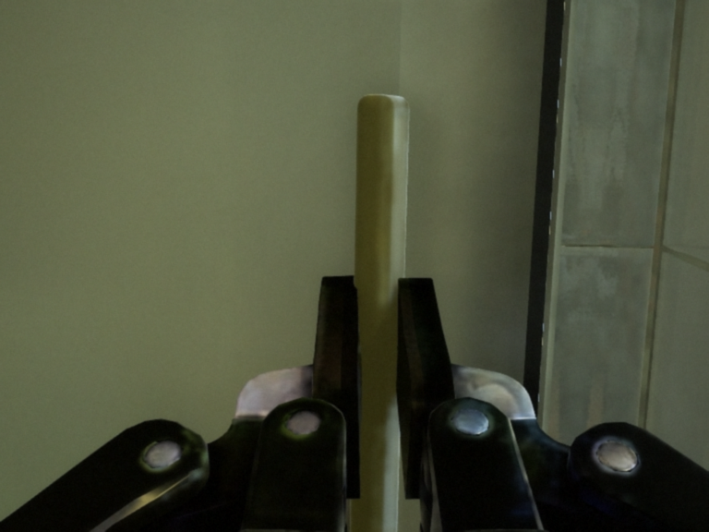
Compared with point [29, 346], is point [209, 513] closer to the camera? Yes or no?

yes

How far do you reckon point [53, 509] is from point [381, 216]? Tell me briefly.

Looks like 70 millimetres.

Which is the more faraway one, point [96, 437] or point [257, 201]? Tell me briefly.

Point [96, 437], by depth.

